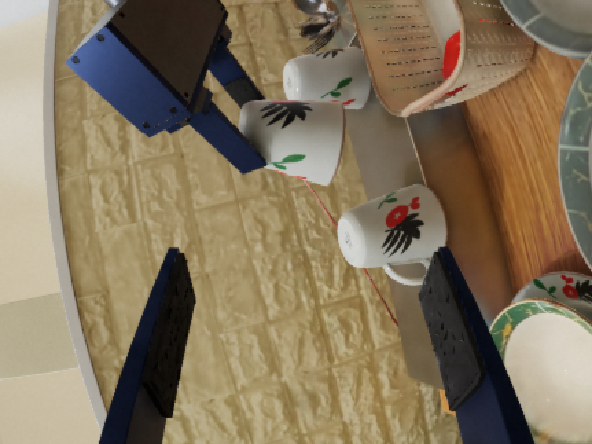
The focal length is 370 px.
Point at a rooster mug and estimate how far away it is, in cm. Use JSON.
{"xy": [322, 125], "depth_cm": 31.2}
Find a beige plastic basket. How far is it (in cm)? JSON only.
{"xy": [448, 0], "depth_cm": 35.0}
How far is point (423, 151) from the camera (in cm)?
36.9
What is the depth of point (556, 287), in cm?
27.4
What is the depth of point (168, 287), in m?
0.110
